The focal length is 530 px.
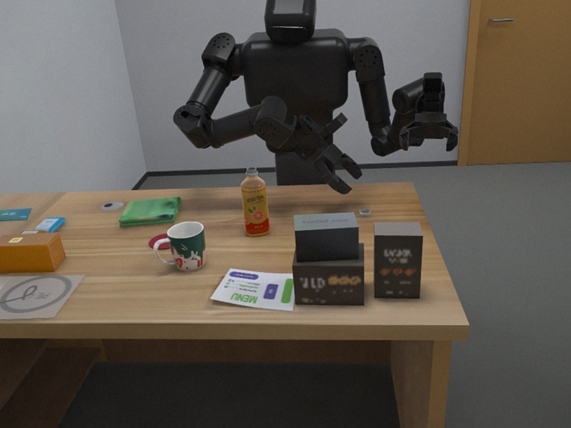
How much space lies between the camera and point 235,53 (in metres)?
1.687

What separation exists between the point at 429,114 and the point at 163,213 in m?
0.807

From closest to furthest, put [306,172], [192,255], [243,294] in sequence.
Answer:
[243,294], [192,255], [306,172]

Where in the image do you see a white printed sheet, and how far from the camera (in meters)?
(277, 295), 1.184 meters

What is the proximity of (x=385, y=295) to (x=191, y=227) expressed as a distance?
0.517 m

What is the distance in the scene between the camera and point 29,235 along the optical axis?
1373 millimetres

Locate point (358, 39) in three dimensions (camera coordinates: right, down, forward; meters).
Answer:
(0.230, -0.552, 1.673)

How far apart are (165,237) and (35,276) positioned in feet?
1.118

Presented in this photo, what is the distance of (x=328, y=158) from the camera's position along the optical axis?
4.765ft

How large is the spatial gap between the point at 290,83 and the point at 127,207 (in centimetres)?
64.0

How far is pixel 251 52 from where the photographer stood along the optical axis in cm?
163.8

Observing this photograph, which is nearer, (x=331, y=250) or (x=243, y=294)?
(x=331, y=250)

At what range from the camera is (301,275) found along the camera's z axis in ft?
3.657

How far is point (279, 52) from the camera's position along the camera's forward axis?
1631 millimetres

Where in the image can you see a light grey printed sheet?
(57,289)

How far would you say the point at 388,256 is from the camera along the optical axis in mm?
1104

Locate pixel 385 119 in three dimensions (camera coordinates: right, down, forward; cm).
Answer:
(33.2, -31.5, 176.3)

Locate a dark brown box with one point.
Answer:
(395,240)

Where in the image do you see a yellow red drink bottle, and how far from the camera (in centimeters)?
(260, 219), 143.4 centimeters

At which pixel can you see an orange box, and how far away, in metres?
(19,255), 1.333 metres

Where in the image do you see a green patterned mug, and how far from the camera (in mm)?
(189, 254), 1281 mm

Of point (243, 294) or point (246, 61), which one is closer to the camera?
point (243, 294)

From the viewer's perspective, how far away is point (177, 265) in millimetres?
1316
